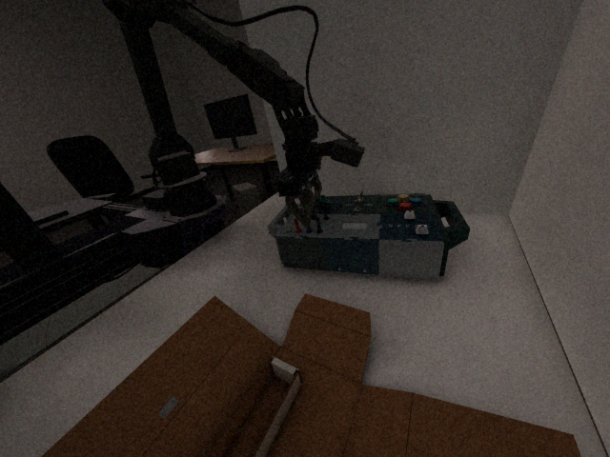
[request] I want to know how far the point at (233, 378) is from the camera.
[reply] roughly 288 mm
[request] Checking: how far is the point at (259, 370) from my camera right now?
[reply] roughly 302 mm
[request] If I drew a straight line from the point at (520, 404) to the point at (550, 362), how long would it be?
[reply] roughly 74 mm
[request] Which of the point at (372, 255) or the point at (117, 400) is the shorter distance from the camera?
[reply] the point at (117, 400)
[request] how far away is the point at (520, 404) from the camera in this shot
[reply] roughly 235 mm
